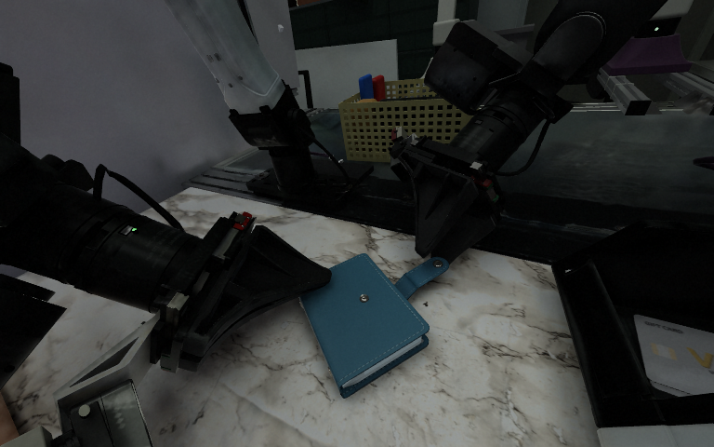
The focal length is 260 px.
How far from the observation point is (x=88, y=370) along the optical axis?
4.85 inches

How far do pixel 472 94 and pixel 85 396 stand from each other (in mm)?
361

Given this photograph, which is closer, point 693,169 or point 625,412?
point 625,412

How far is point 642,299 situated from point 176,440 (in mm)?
357

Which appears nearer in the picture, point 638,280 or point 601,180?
point 638,280

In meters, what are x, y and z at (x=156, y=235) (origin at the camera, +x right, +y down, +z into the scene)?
(-0.131, 0.008, 0.173)

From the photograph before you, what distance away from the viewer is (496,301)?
0.24m

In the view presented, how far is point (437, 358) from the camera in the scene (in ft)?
0.67

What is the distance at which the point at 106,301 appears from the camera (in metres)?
0.30

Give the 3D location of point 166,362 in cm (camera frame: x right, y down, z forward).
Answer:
(-12.2, 8.9, 16.9)

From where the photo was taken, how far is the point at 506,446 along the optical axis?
15.6 cm

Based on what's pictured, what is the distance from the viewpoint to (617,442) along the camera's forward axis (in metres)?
0.13

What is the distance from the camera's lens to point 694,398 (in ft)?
0.38

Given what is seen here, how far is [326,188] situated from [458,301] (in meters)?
0.26

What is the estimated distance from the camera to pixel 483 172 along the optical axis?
235mm

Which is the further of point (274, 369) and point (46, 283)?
point (46, 283)

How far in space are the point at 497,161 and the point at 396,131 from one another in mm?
140
